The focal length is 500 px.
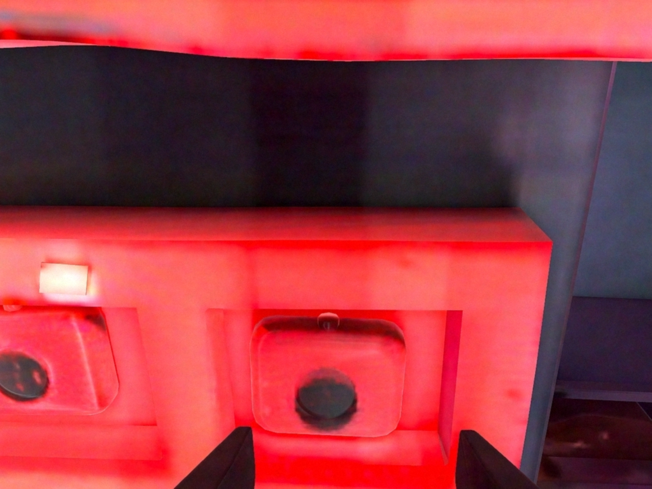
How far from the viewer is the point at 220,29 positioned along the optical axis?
7.4cm

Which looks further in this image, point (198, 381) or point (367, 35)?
point (198, 381)

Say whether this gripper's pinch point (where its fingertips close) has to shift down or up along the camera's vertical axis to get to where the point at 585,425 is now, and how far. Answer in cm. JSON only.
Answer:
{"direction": "down", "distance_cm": 23.0}

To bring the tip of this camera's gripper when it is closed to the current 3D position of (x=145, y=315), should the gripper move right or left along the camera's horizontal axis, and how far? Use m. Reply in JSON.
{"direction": "left", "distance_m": 0.050}

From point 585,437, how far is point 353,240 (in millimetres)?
809

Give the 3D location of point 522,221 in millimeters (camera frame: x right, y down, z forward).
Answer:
(48, -6, 122)

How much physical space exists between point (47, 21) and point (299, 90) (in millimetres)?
61

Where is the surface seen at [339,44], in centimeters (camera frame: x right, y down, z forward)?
(0.2, -3.0, 7.4)

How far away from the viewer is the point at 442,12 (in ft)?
0.237

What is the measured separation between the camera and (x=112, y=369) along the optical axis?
13.9cm

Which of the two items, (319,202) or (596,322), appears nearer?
(319,202)

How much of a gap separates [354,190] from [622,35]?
0.072 meters

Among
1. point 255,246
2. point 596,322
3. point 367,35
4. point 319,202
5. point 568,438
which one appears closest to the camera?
point 367,35

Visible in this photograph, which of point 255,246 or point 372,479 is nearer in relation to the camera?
point 255,246

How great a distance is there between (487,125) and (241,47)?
0.074 m

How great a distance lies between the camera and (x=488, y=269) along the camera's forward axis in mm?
113

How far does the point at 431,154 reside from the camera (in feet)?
0.424

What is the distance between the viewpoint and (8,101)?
0.423ft

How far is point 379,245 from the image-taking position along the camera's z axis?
112 millimetres

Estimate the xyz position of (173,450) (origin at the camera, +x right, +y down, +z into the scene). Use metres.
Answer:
(-0.042, 0.056, 0.136)

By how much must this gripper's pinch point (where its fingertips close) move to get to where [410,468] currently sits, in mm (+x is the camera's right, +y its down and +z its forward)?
(17, 17, 29)

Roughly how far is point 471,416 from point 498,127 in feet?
0.244

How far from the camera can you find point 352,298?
0.383 ft

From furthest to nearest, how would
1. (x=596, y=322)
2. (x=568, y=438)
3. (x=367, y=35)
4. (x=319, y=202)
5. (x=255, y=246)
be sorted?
1. (x=596, y=322)
2. (x=568, y=438)
3. (x=319, y=202)
4. (x=255, y=246)
5. (x=367, y=35)

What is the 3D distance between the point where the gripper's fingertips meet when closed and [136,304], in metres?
0.061

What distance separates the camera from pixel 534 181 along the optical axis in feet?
0.429
